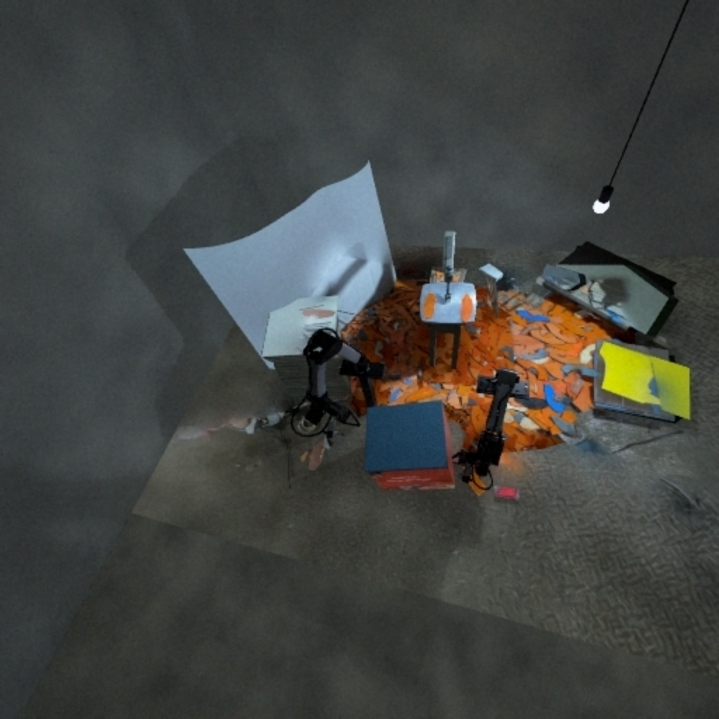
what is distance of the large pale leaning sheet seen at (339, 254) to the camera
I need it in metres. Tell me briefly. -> I'd estimate 2.05 m.
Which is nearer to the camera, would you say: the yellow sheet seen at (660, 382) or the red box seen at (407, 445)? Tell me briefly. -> Pretty sure it's the red box.
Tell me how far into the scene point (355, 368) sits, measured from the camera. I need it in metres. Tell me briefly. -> 1.70 m from the camera.
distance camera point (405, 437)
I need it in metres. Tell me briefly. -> 1.59 m, roughly.
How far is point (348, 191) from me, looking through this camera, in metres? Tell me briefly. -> I'd say 1.87 m.
